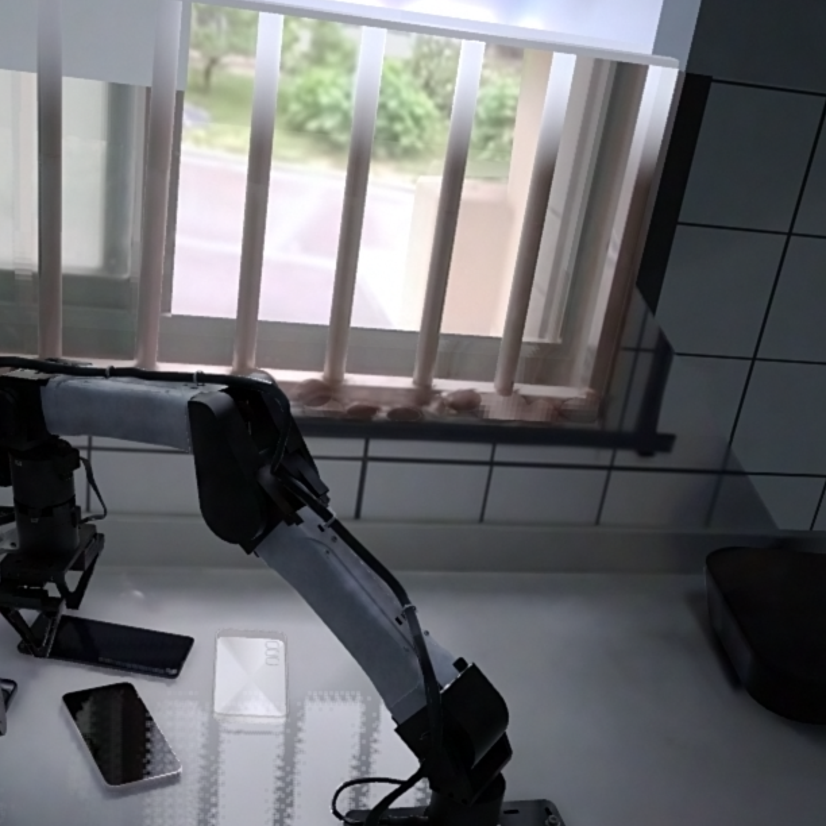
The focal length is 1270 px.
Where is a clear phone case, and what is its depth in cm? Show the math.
Location: (249, 687)
Opposite edges: (213, 674), (288, 677)
Span in pixels = √((288 − 213)² + (677 − 674)²) = 75 px
Physical span ≈ 7.6 cm
Distance = focal length × physical span ÷ span in pixels = 1270 × 7.6 ÷ 75 = 128.7 cm
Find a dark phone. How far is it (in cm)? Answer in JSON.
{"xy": [100, 644], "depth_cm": 129.0}
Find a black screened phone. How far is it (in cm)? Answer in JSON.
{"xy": [131, 747], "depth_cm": 116.0}
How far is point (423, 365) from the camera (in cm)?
143.8
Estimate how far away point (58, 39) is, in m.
1.189
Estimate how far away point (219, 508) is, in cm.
106.3
